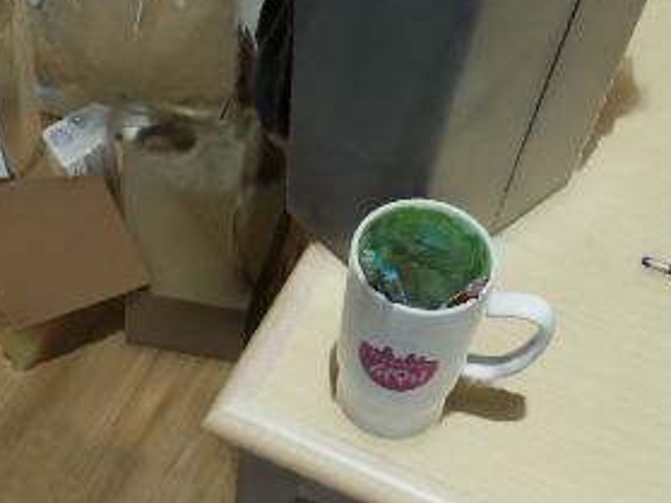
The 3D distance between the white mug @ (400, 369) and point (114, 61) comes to 1.23 m.
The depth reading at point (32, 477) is 1.66 m.
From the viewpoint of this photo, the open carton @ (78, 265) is 1.67 m away.
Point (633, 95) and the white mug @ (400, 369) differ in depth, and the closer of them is the white mug @ (400, 369).
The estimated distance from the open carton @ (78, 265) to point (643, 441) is 0.97 m.
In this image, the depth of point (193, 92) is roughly 1.89 m.
